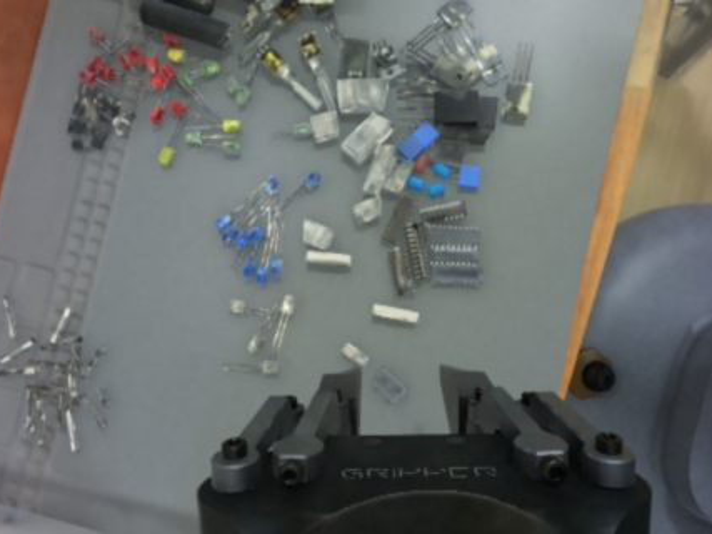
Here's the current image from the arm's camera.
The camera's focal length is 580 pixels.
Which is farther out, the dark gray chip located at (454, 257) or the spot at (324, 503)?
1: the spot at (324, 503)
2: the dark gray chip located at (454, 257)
2
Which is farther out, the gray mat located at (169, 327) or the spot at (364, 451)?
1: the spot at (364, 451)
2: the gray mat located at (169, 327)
2
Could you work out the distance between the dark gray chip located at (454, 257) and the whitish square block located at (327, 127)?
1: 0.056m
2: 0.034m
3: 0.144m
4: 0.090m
4
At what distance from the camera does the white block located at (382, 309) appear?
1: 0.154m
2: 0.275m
2
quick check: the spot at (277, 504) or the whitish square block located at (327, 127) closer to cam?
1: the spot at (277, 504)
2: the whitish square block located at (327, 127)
1
